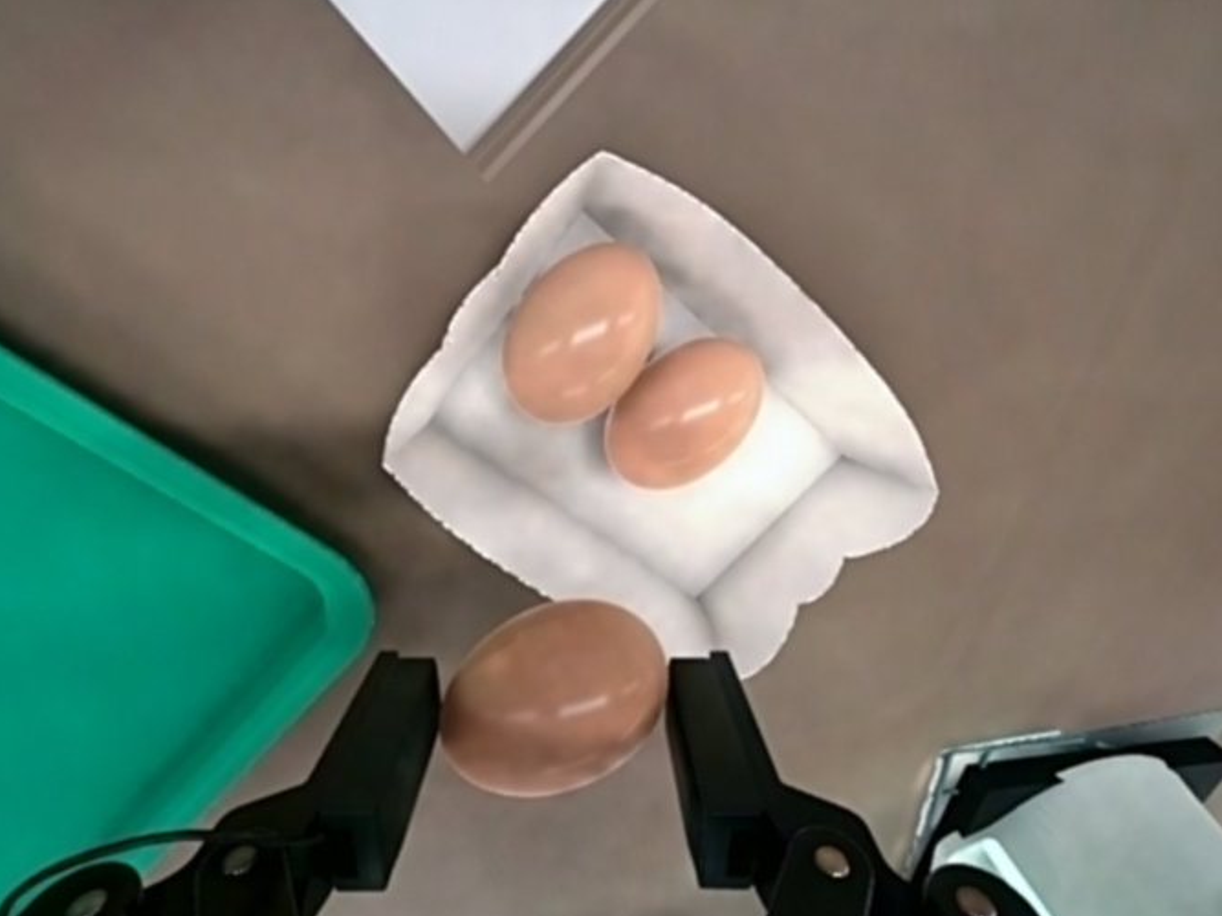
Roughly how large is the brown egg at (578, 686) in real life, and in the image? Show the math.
Physical size: about 5.5 cm
Edges: (445, 753), (661, 645)
Size in the image = sqrt((661 - 445)^2 + (753 - 645)^2) = 241 px
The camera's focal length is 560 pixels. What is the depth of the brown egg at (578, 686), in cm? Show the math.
Depth = focal length * physical size / size in the image = 560 * 5.5 / 241 = 12.8 cm
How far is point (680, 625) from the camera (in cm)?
23.2
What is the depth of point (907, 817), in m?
0.36
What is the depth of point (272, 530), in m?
0.19
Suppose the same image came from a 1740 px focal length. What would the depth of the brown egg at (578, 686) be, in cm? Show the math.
Depth = focal length * physical size / size in the image = 1740 * 5.5 / 241 = 39.7 cm
